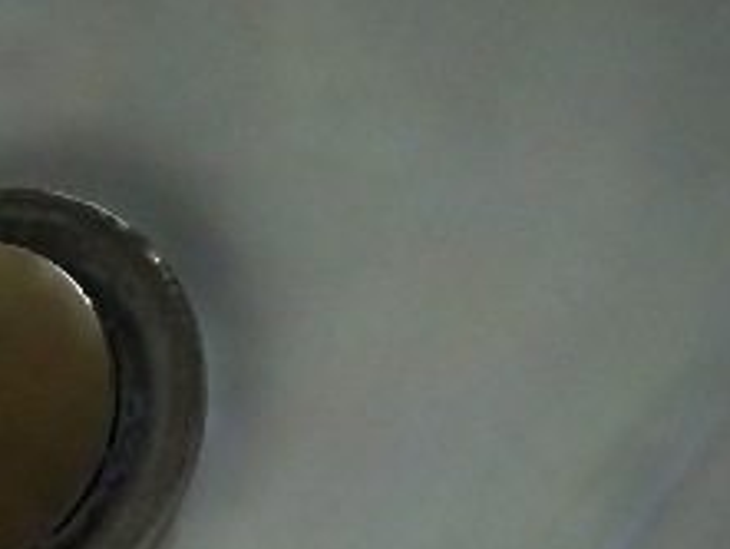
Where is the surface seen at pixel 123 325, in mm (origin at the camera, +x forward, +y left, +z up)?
(164, 27, -6)

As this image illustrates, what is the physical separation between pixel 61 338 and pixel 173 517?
0.074 ft

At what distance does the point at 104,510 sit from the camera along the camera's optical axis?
0.507 ft

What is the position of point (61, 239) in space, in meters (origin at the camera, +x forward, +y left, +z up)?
(0.170, 0.035, 0.004)

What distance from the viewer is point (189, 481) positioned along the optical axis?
156 mm

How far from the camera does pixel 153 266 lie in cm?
16.5

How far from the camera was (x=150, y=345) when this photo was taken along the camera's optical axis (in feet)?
0.529

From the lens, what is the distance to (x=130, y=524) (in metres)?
0.152

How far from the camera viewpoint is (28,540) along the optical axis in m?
0.150

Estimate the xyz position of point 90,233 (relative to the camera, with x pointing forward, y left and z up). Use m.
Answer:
(0.169, 0.032, 0.005)

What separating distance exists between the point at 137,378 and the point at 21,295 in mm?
16

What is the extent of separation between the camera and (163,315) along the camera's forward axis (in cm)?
16.2

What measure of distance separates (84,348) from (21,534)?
2.0 centimetres

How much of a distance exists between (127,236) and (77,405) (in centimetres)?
2.3

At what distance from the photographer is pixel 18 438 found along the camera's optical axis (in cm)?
15.4

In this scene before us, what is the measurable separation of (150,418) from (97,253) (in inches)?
0.87

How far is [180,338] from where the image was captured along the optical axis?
0.525 feet

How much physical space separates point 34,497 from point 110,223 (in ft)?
0.112
